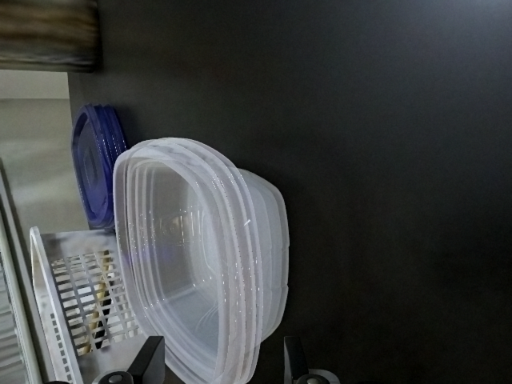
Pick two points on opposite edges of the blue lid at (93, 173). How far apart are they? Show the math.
Real size ≈ 17.8 cm
Endpoints: (80, 108), (104, 227)
Size in pixels = √((104 − 80)² + (227 − 108)²) = 121 px
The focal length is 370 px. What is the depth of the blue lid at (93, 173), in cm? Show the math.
Depth = focal length × real size ÷ size in pixels = 370 × 17.8 ÷ 121 = 54.4 cm
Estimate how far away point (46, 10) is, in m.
0.48
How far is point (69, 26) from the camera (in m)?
0.50
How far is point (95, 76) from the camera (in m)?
0.58
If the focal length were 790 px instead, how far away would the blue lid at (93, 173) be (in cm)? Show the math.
Depth = focal length × real size ÷ size in pixels = 790 × 17.8 ÷ 121 = 116.2 cm
